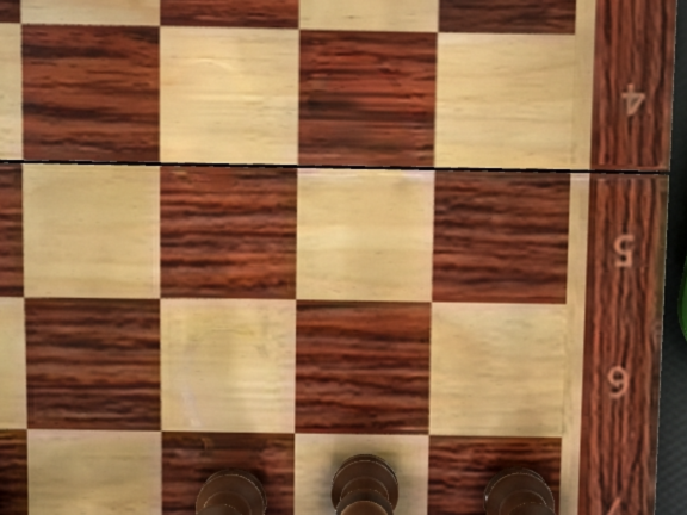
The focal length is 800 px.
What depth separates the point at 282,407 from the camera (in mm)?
182

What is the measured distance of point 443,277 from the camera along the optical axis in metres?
0.179

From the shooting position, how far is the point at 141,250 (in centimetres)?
18.1

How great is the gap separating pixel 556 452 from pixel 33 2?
0.502ft

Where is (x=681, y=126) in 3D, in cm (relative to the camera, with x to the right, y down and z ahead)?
(8.6, -3.3, 20.2)

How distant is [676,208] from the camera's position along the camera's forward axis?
203 mm

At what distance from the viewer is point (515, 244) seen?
17.8 cm

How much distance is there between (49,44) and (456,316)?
0.353 feet

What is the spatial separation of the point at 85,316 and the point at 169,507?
4.7 centimetres

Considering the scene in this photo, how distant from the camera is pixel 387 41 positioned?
0.176 meters

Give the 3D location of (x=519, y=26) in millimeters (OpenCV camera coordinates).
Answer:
(39, -51, 175)

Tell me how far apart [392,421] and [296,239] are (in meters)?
0.047

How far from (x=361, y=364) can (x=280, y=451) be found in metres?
0.027

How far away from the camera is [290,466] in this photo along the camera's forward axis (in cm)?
18.3

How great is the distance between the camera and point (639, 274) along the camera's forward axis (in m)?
0.177

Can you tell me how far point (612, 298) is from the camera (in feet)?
0.583

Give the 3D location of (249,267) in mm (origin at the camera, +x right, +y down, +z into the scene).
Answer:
(-21, 2, 180)

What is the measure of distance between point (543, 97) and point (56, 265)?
0.375 ft
